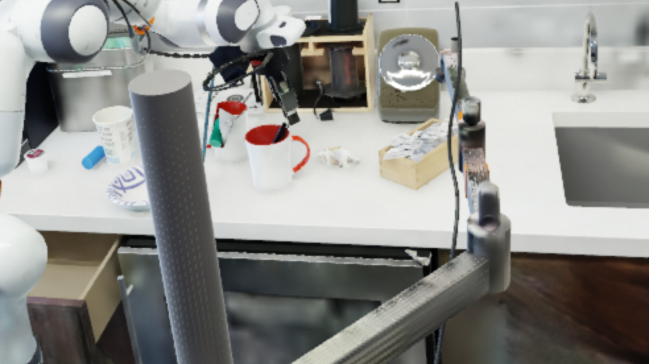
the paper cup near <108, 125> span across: 7 cm
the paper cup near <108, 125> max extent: 13 cm
